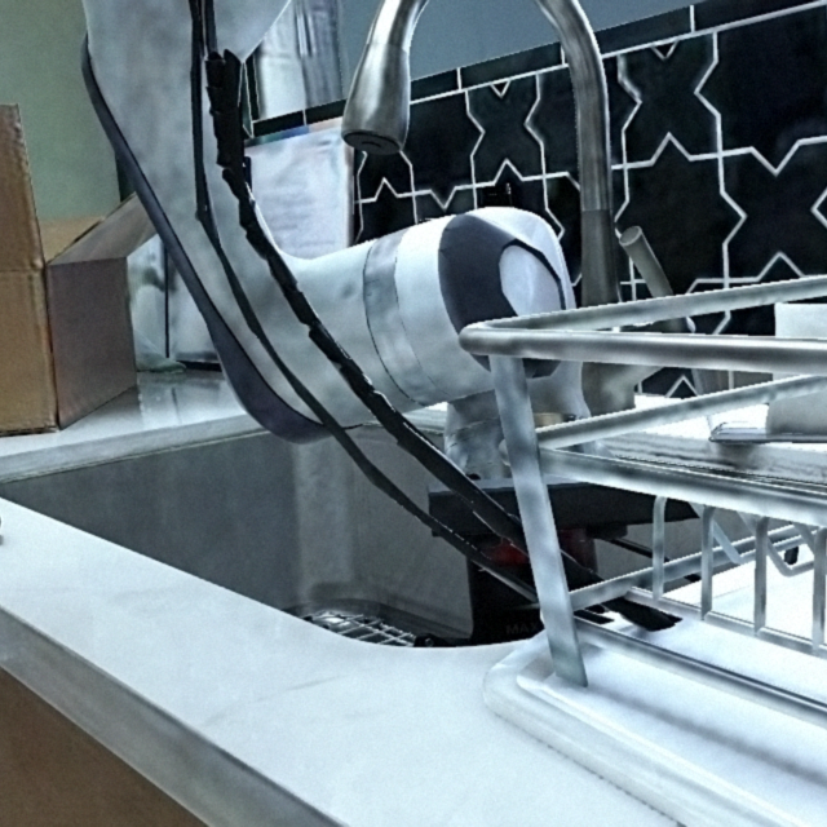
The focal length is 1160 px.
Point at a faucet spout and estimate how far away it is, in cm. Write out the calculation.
Location: (385, 51)
Edges: (355, 69), (409, 78)
Apparent size = √((409 − 355)² + (78 − 69)²) = 55 px
Actual size ≈ 3.8 cm
Distance from the camera = focal length × actual size / apparent size = 1160 × 3.8 / 55 = 80.1 cm
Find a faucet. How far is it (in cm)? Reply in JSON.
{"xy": [601, 275], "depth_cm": 96.2}
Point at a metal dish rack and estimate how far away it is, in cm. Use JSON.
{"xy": [518, 339], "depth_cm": 36.3}
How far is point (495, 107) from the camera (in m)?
1.174
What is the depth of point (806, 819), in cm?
30.4
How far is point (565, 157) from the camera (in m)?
1.107
